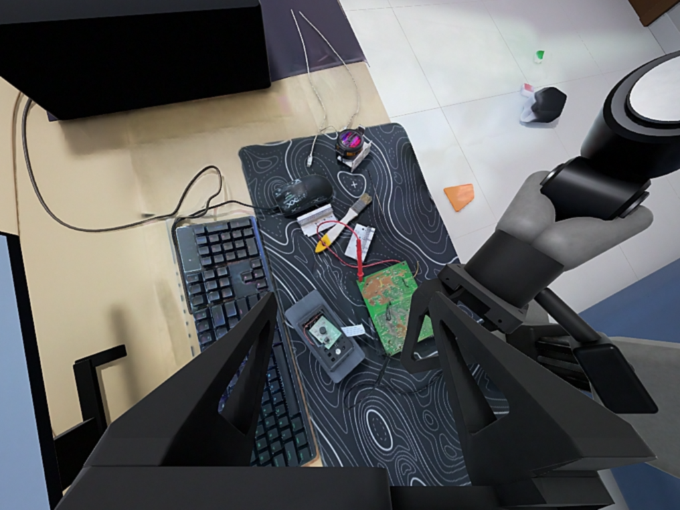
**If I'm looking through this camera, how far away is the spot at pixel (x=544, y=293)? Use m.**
about 0.178 m

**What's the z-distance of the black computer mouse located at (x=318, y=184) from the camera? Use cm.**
about 45.5 cm

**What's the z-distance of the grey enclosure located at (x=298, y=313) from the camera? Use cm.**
about 38.7 cm

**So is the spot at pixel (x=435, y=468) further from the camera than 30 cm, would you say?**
yes

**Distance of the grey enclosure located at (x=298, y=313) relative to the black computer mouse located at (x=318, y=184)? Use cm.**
about 25.6 cm

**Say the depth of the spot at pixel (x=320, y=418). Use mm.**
about 398 mm

